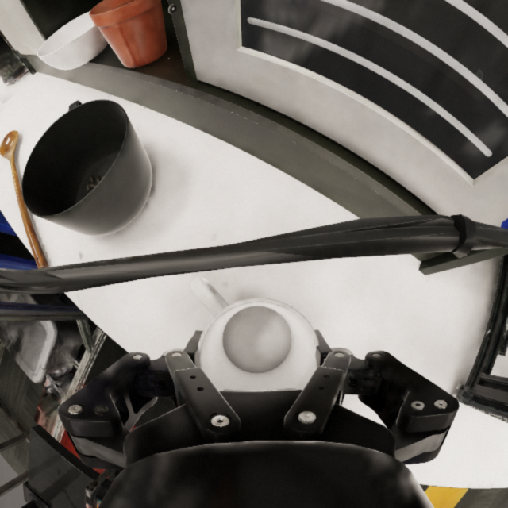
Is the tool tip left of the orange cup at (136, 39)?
no
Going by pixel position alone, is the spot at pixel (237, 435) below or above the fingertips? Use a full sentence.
In the picture, the spot at pixel (237, 435) is below the fingertips.
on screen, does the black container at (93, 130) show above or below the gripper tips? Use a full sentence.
The black container at (93, 130) appears above the gripper tips in the photo.
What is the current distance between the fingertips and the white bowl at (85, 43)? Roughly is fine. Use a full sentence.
The Euclidean distance from the gripper fingertips to the white bowl is 15 inches.
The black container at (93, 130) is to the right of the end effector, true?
no
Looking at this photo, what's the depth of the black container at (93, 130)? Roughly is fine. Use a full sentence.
The black container at (93, 130) appears at a camera distance of 9 inches.
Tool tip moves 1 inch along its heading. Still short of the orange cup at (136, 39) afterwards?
no
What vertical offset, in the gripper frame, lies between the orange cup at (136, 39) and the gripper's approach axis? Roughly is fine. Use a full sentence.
The tool-frame vertical offset from the gripper line to the orange cup at (136, 39) comes out to 11 inches up.
